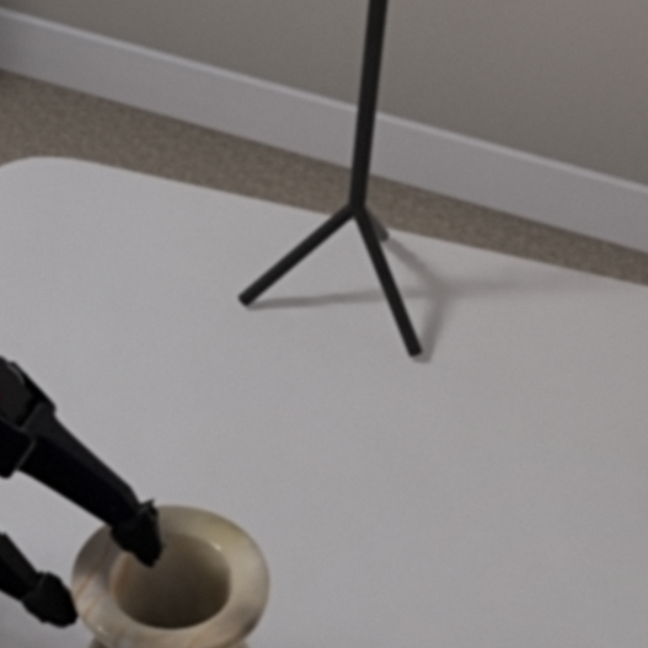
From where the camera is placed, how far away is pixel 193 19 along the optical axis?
99.29 inches

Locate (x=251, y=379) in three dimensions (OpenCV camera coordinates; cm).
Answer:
(-4.0, 3.0, 112.7)

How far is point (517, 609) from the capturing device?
101.8cm

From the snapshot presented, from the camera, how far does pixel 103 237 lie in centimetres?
120.8

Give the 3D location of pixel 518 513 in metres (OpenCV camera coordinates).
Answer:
(0.099, 0.097, 1.066)

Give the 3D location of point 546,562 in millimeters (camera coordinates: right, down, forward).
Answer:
(111, 119, 1042)

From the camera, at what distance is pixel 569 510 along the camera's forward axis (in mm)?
1070

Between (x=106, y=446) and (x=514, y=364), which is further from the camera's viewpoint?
(x=514, y=364)

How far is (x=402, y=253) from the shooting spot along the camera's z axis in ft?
3.991

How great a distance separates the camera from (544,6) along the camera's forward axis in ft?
7.659

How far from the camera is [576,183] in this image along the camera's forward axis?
245.2cm

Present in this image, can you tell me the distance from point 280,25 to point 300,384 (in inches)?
55.50

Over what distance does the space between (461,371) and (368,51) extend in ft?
0.631

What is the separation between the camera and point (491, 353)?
1.157 meters

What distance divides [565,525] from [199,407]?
203mm

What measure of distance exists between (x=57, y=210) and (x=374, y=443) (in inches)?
10.22

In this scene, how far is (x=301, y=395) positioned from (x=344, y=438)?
0.039 metres

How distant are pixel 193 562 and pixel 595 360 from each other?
0.437 metres

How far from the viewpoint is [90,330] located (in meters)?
1.147
